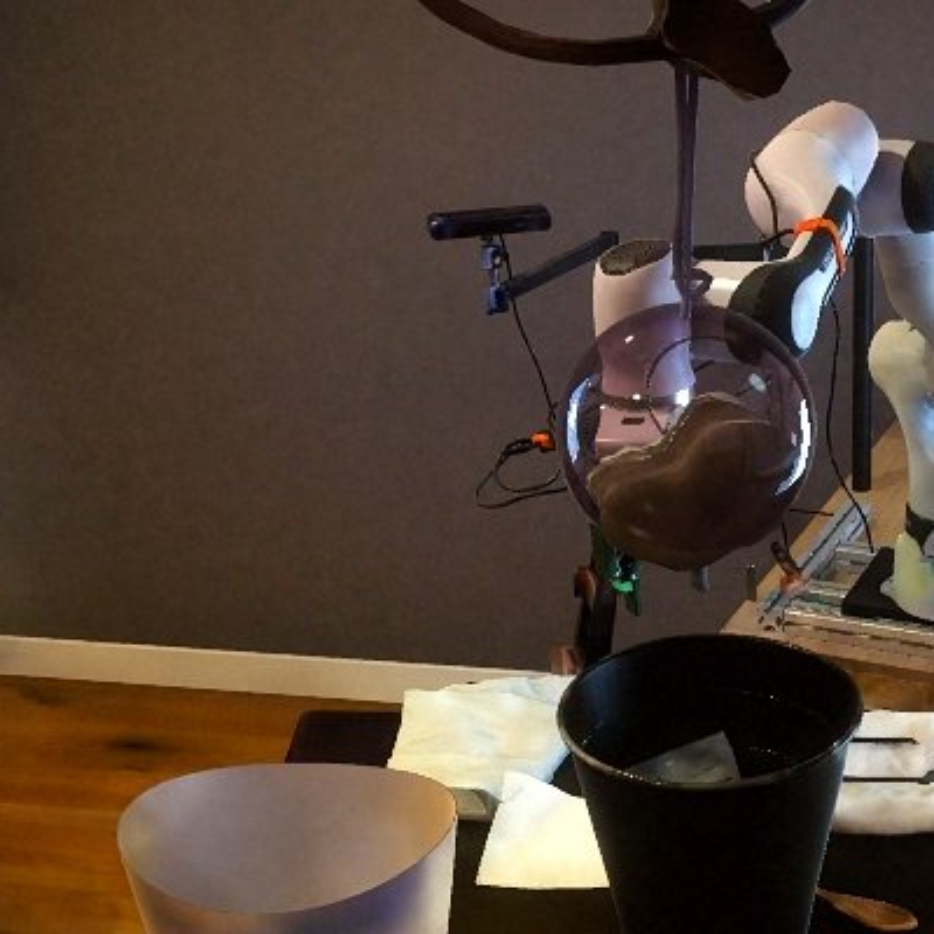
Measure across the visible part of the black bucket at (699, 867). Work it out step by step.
Physical size ≈ 23.2 cm
Edges: (579, 783), (840, 783)
Size in the image = 840 - 579 = 261 px
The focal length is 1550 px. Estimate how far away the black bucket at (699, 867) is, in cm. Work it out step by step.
Distance = focal length × physical size / size in the image = 1550 × 23.2 / 261 = 137.8 cm
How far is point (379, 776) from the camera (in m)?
1.26
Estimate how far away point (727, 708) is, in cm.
156.6
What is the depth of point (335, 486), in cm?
336.8
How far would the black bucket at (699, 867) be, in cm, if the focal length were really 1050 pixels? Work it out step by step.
Distance = focal length × physical size / size in the image = 1050 × 23.2 / 261 = 93.3 cm
